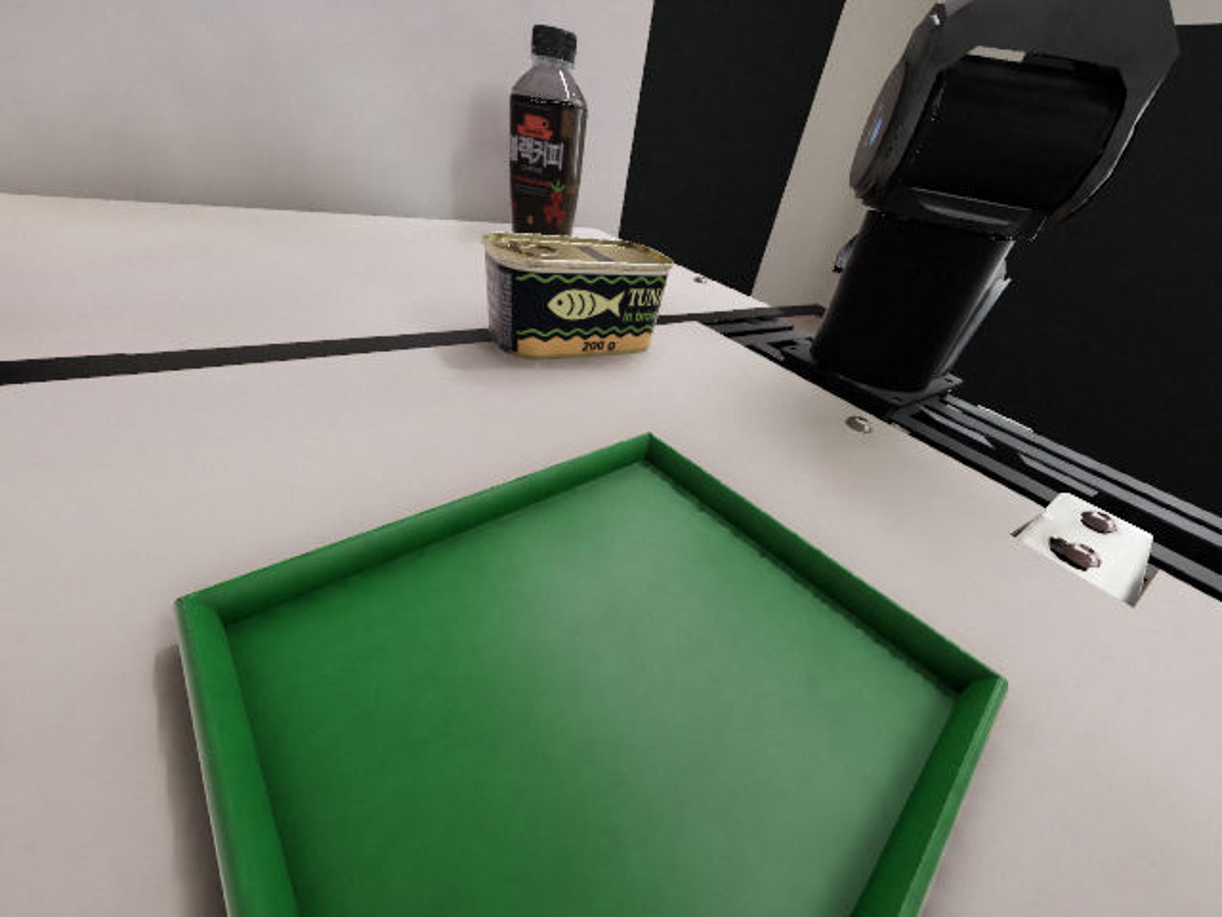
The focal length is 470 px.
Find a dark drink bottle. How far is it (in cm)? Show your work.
Position in the image: (552, 142)
Edges: (509, 144), (583, 147)
Span in pixels = √((583 - 509)² + (147 - 144)²) = 74 px
Actual span ≈ 6.8 cm
Distance from the camera = focal length · actual span / span in pixels = 470 · 6.8 / 74 = 43.2 cm
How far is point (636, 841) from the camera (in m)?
0.080
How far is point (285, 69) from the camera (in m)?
0.376
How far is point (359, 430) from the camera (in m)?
0.170
